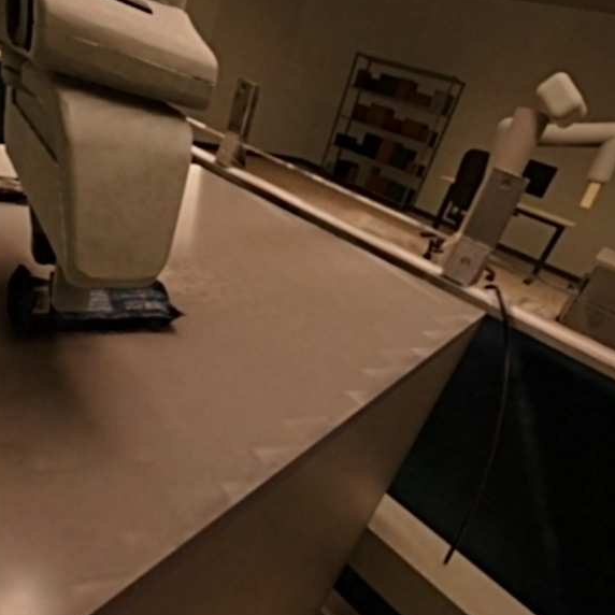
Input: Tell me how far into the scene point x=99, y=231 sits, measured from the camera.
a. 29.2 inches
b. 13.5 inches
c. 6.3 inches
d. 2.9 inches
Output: c. 6.3 inches
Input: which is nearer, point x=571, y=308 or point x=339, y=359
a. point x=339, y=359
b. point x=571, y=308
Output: a. point x=339, y=359
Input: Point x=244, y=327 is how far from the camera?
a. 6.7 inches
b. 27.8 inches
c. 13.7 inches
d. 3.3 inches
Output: c. 13.7 inches
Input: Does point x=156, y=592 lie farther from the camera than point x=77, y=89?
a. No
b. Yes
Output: b. Yes
